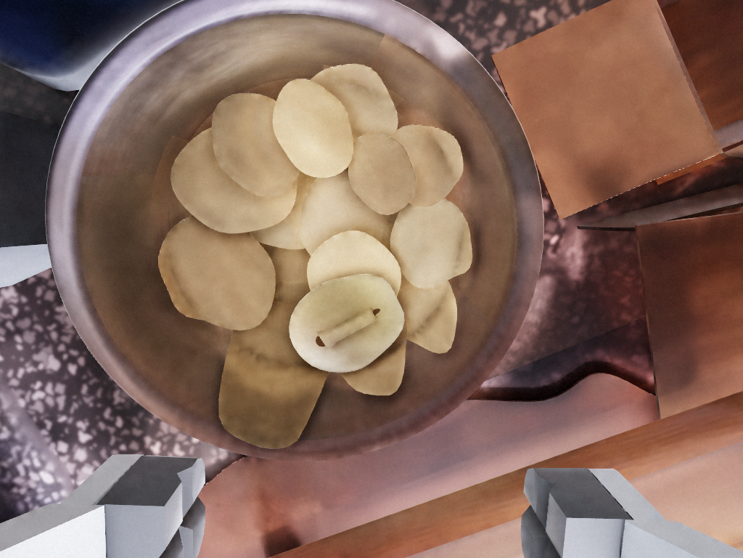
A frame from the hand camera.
### How do I reposition the tool tip sideways and up or down so it's aimed at the spot at (75, 143) (inches)?
Left 5.7 in, then up 3.4 in.

### What's the approach distance from the fingertips to the spot at (352, 99) (inches)?
Around 9.2 in.

### how much to nudge the hand left or right for the spot at (352, 99)
I need it in inches.
Left 0.3 in.

### To aim at the spot at (352, 99), must I shift up or down in what my camera sees?
Up.

### Which way should the end effector shift to line up with the spot at (416, 335), left or right?
Right.

### How far does the TCP still need to travel forward to reach the level of the spot at (75, 143) (inches)?
Around 6.8 in.

